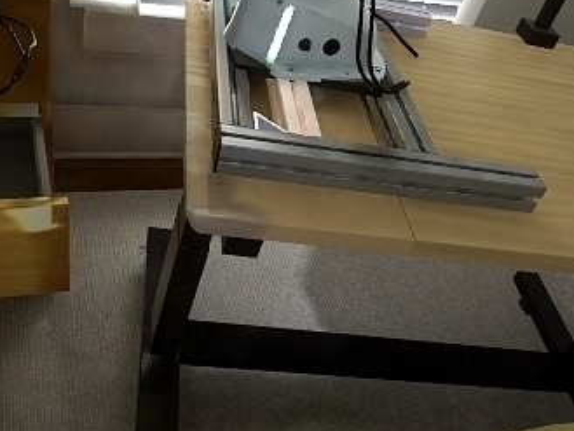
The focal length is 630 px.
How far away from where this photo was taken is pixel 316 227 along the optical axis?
0.649m

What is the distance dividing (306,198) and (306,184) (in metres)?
0.021

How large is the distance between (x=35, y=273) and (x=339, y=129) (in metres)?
0.554

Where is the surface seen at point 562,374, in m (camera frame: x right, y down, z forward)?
(0.638, 0.367, 1.496)

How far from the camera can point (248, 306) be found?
1.498 m

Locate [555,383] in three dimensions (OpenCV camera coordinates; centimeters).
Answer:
(61.1, 38.0, 147.0)

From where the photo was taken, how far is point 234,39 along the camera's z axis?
0.808m

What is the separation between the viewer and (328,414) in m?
1.336

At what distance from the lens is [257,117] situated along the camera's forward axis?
27.99 inches

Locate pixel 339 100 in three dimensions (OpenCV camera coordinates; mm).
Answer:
(72, -159, 866)

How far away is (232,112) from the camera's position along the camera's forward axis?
2.369ft

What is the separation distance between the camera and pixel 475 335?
5.283 ft

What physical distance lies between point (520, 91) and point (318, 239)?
0.562 m

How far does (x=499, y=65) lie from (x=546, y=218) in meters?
0.429

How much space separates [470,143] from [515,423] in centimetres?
84.6

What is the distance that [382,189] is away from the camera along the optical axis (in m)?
0.714

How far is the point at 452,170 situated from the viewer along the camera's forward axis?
2.366ft
